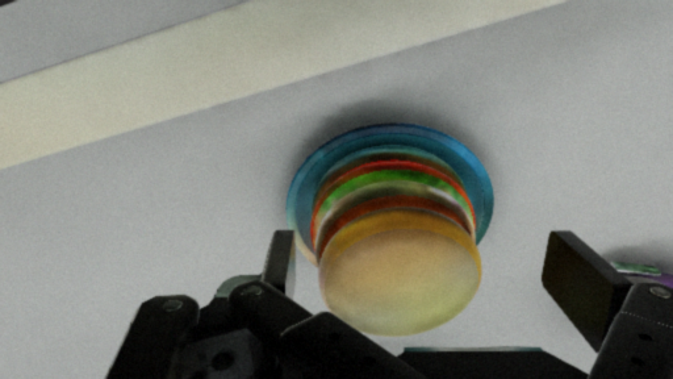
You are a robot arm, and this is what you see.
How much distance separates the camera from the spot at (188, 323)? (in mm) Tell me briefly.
About 102 mm.

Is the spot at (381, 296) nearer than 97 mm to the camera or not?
no

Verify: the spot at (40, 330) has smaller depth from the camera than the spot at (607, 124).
no

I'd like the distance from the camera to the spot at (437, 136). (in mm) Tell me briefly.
It's 202 mm away.

